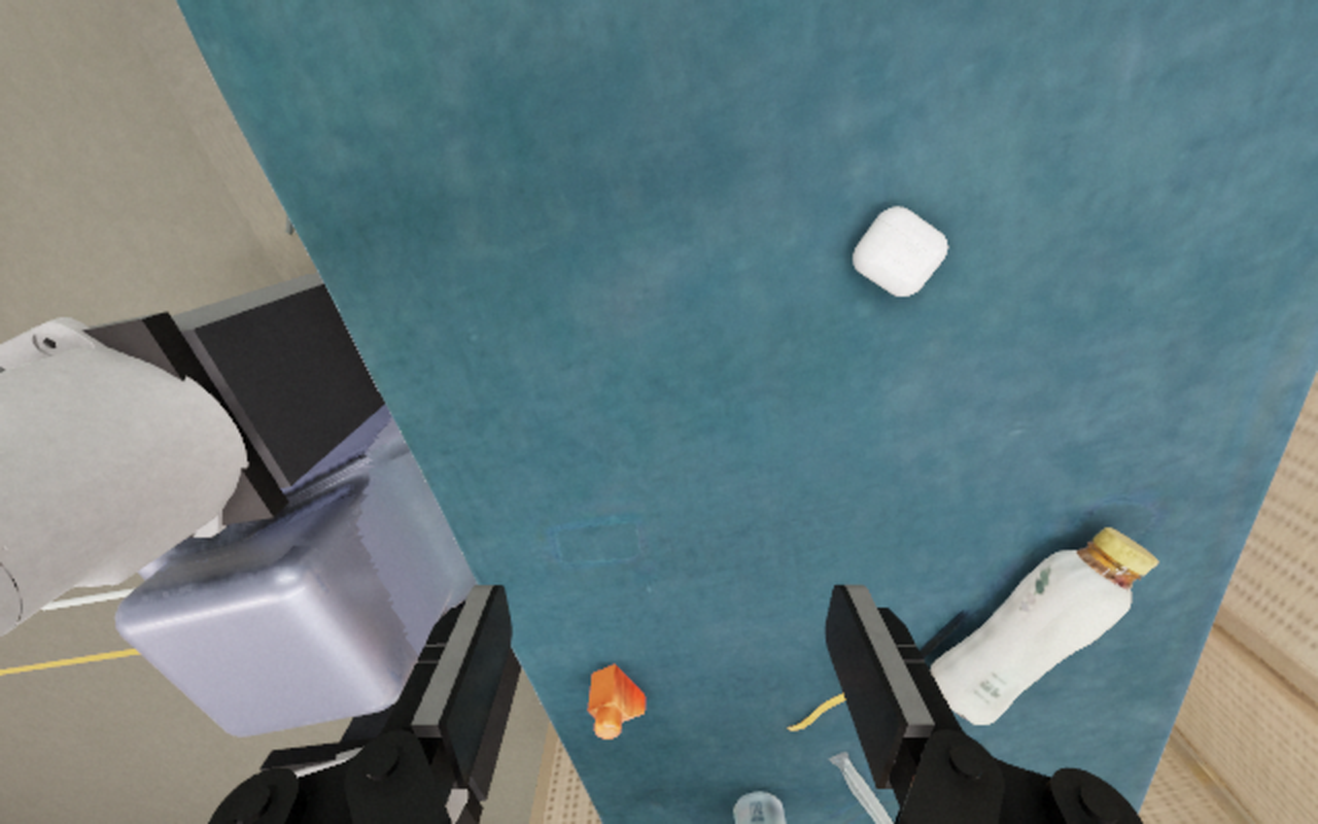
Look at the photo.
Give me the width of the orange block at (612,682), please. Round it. 5 cm.
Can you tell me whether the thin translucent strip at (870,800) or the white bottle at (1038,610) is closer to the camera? The white bottle.
